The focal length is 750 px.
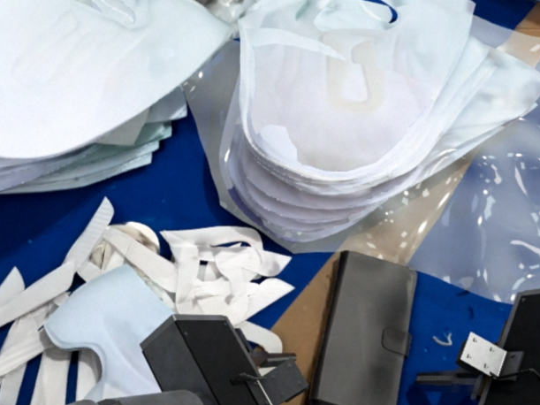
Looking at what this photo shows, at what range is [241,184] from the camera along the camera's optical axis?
84.5cm

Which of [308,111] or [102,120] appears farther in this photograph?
[308,111]

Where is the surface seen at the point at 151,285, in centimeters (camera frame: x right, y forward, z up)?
(-12.5, 79.6, -8.7)

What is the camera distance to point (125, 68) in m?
0.814

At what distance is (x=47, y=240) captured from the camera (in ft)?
2.731

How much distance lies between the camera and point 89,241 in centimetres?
81.3

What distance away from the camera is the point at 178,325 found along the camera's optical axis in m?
0.603

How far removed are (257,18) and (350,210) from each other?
0.897 ft

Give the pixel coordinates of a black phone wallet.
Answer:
[376,324]

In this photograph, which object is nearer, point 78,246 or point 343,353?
point 343,353

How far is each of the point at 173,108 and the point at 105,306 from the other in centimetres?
25.6

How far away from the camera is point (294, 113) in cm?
81.4

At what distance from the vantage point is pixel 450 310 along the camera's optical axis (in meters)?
0.807

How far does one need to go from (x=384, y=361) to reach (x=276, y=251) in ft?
0.550

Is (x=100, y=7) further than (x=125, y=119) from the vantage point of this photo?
Yes

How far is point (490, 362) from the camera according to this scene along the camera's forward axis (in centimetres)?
64.5

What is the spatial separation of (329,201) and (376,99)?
0.430ft

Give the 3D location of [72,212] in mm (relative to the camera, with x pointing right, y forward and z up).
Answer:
(-224, 851, -11)
